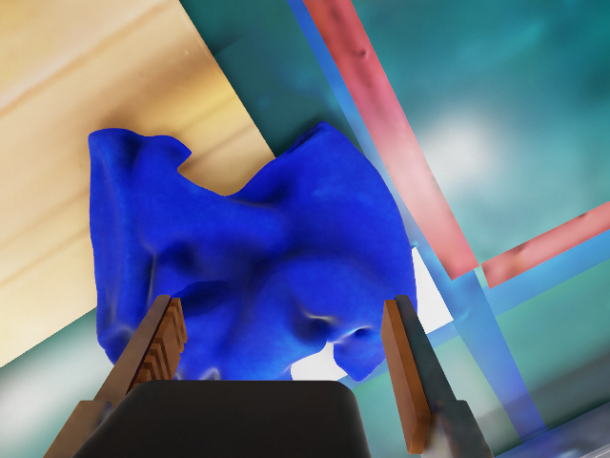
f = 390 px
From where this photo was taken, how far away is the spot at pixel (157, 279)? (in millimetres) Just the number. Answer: 153
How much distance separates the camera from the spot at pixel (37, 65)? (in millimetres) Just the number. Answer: 150
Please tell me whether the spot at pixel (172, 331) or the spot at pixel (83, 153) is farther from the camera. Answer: spot at pixel (83, 153)
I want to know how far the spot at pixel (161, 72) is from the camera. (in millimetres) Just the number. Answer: 156
